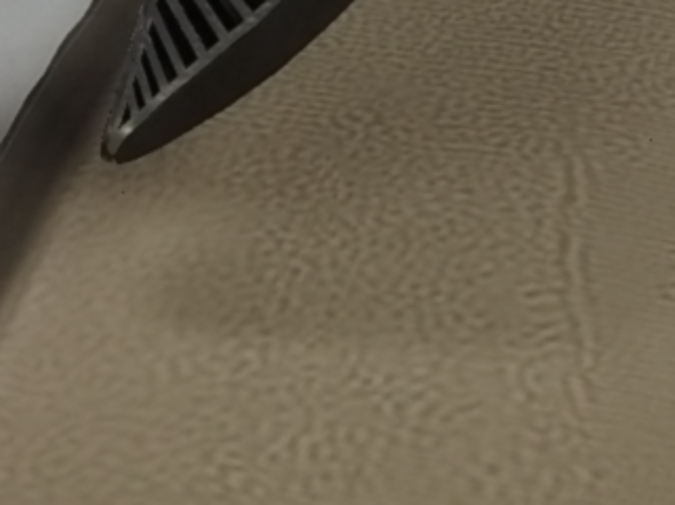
So how far away from us is point 480,118 in this picture? Round it.
Answer:
23 inches.
Work out which of point 13,17 and point 341,411 is closer to the camera.
Answer:
Point 341,411 is nearer.
How far from the camera would you say point 171,482 is? Round it.
Answer:
Around 20 inches.
